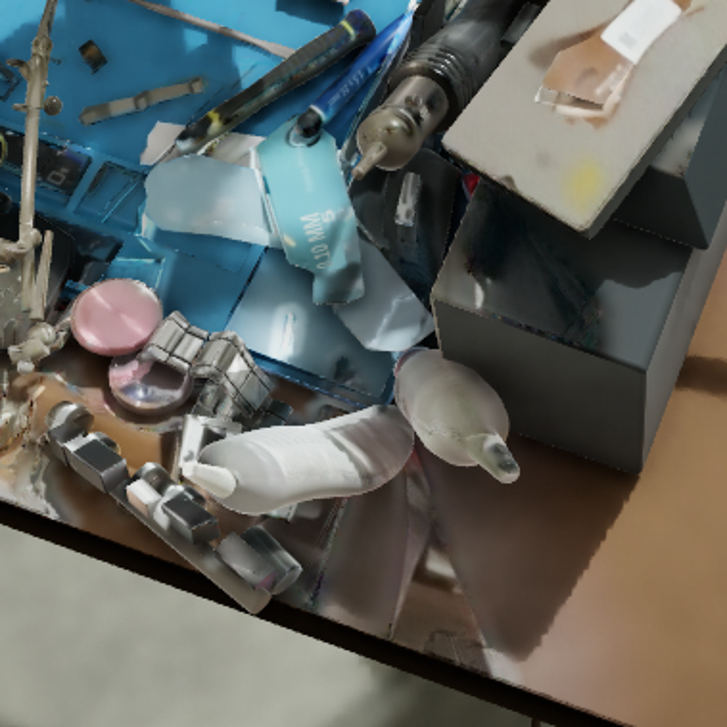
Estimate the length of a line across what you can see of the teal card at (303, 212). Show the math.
True span: about 3.9 cm
Endpoints: (274, 221), (350, 200)
Span in the image = sqrt((350 - 274)^2 + (221 - 200)^2) = 79 px
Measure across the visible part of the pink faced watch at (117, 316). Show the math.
True span: about 5.0 cm
Endpoints: (63, 311), (162, 321)
Span in the image = sqrt((162 - 63)^2 + (321 - 311)^2) = 100 px
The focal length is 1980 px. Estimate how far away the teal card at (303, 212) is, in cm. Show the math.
Depth = focal length * true span / span in the image = 1980 * 3.9 / 79 = 97.7 cm
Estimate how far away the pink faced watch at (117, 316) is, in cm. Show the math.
Depth = focal length * true span / span in the image = 1980 * 5.0 / 100 = 99.0 cm
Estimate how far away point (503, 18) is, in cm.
90.5
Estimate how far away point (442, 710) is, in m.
1.63
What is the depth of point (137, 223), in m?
0.99
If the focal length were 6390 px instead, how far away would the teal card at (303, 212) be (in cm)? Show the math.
Depth = focal length * true span / span in the image = 6390 * 3.9 / 79 = 315.5 cm
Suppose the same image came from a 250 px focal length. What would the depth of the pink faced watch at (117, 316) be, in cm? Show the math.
Depth = focal length * true span / span in the image = 250 * 5.0 / 100 = 12.5 cm
